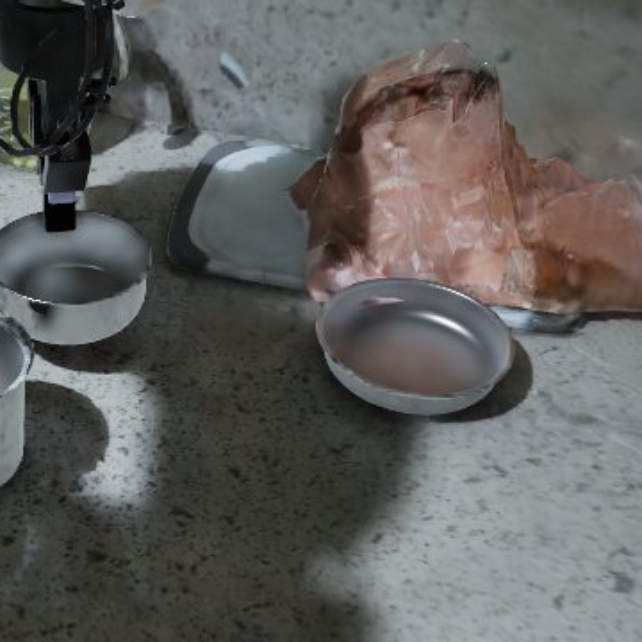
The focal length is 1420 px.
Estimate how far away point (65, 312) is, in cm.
91.3
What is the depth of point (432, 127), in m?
1.010
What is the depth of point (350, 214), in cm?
105.1
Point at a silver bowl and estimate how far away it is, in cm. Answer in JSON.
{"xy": [59, 289], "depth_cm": 98.7}
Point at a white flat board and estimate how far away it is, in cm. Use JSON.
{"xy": [220, 211], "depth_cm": 111.0}
